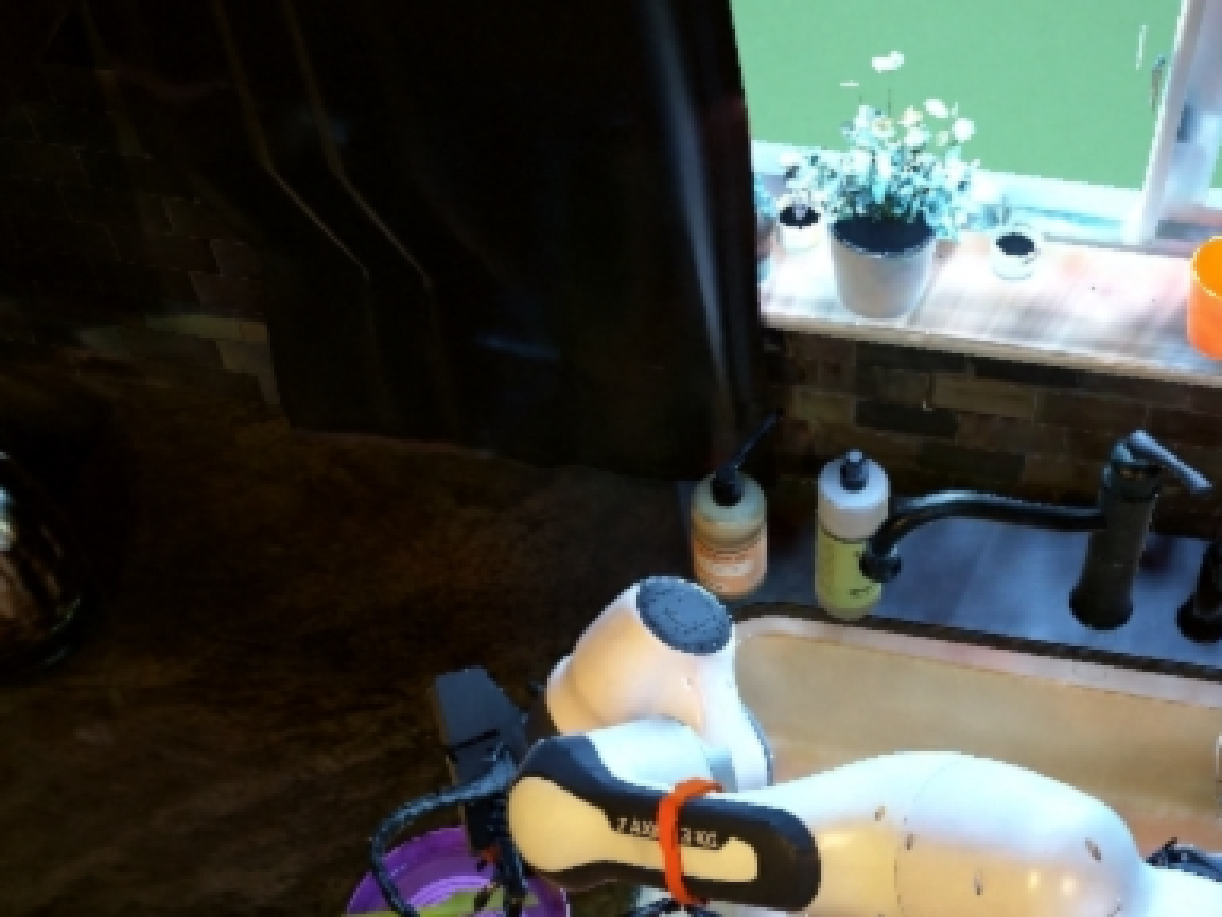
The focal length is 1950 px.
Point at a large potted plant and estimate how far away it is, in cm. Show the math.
Position in the image: (908, 221)
Edge pixels: (827, 235), (970, 172)
Size in the image = sqrt((970 - 827)**2 + (235 - 172)**2) = 156 px
True size ~ 12.6 cm
Distance = focal length * true size / size in the image = 1950 * 12.6 / 156 = 157.5 cm
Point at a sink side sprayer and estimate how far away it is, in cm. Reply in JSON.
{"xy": [1214, 587], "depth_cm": 172.9}
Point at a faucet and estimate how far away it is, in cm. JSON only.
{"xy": [1093, 600], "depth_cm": 176.4}
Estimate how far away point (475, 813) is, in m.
1.34
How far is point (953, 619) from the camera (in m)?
1.80
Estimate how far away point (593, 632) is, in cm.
131.9
